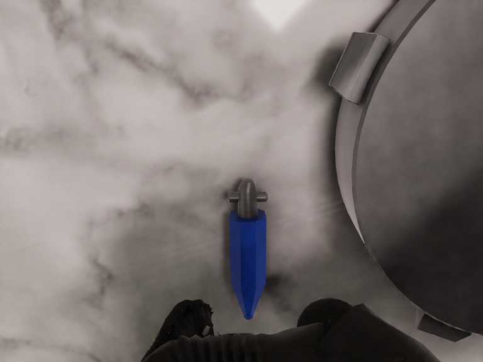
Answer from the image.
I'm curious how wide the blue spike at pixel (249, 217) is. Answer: roughly 1.3 centimetres
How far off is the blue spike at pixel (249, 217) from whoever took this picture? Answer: roughly 16.0 centimetres
